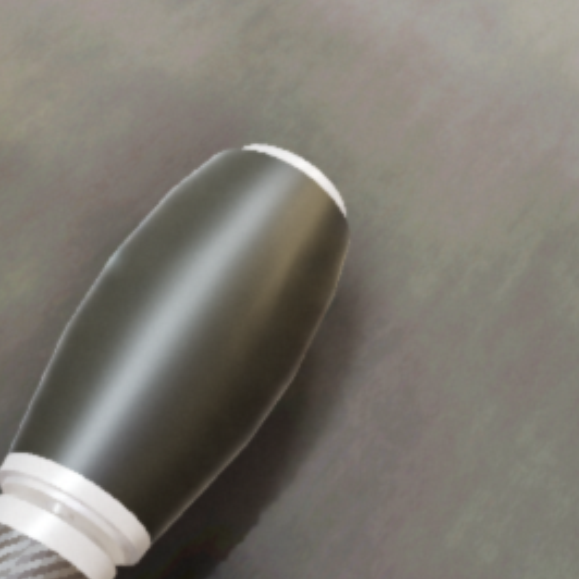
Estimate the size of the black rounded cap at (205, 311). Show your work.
Actual size ≈ 4.5 cm
Edge pixels: (69, 516), (306, 161)
Apparent size = √((306 − 69)² + (516 − 161)²) = 427 px
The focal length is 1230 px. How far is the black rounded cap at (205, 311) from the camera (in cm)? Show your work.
Depth = focal length × actual size / apparent size = 1230 × 4.5 / 427 = 13.0 cm
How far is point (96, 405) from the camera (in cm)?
11.6
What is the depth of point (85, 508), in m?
0.113
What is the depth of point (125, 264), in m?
0.125
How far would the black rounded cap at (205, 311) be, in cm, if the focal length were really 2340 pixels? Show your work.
Depth = focal length × actual size / apparent size = 2340 × 4.5 / 427 = 24.7 cm
